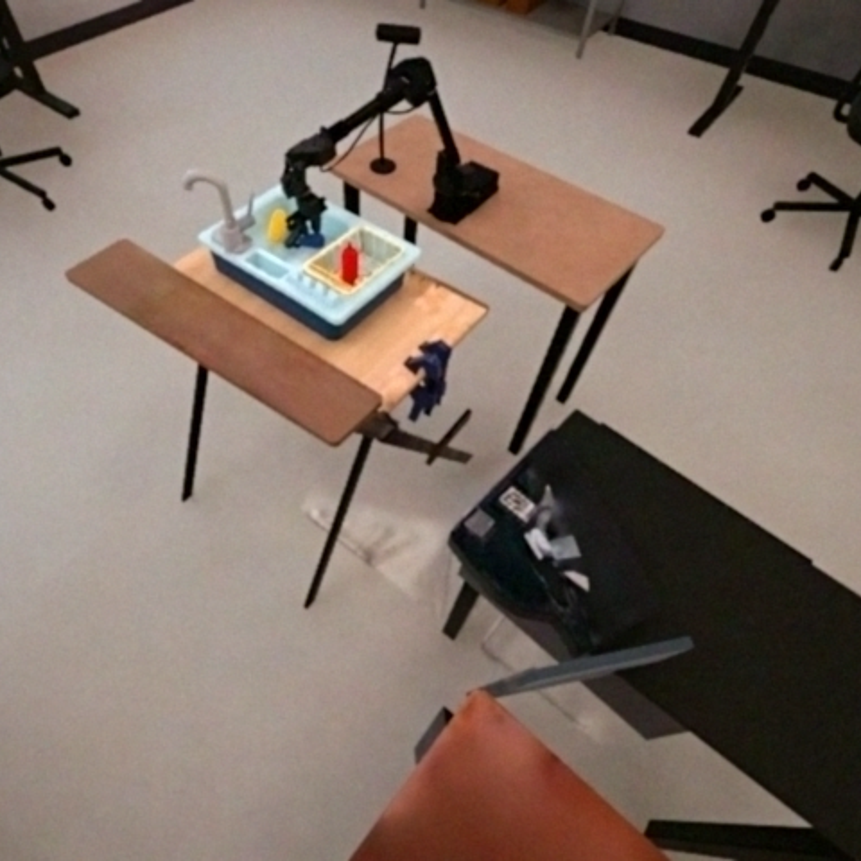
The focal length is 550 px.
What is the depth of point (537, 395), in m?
1.515
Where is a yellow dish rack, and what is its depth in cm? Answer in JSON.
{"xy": [334, 278], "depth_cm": 106.5}
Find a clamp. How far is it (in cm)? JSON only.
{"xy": [427, 393], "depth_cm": 108.8}
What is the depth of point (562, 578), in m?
0.873
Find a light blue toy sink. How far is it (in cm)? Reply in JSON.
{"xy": [268, 268], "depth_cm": 112.5}
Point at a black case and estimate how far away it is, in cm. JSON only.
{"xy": [594, 578], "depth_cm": 87.3}
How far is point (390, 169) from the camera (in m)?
1.443
